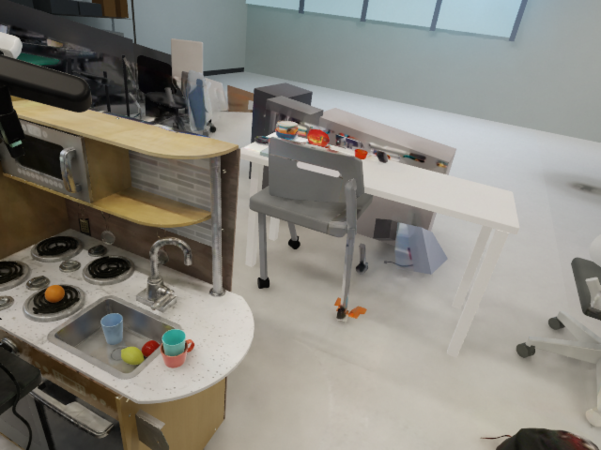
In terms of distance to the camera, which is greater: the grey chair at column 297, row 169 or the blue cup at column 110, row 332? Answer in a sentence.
That's the grey chair.
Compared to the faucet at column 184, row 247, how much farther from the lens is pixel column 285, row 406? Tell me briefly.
Estimated 0.48 m.
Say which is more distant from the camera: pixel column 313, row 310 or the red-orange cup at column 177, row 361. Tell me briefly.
Looks like pixel column 313, row 310.
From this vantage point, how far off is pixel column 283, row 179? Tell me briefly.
Roughly 1.73 m.
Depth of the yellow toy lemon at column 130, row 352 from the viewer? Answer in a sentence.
The yellow toy lemon at column 130, row 352 sits about 0.92 m away.
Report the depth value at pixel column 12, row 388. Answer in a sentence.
It's about 0.62 m away.
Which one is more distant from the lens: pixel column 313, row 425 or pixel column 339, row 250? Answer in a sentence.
Pixel column 339, row 250 is farther.
